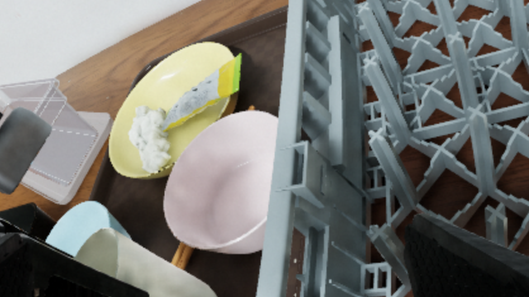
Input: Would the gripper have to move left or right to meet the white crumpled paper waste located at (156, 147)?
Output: left
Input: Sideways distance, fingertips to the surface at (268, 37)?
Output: right 7.3 cm
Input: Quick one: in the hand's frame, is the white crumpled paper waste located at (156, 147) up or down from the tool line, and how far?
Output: down 14.9 cm
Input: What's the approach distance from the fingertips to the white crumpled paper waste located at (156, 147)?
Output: ~32.0 cm
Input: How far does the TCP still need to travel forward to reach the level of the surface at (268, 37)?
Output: ~40.0 cm
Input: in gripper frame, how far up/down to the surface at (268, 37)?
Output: down 4.9 cm
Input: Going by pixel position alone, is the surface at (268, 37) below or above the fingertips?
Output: above
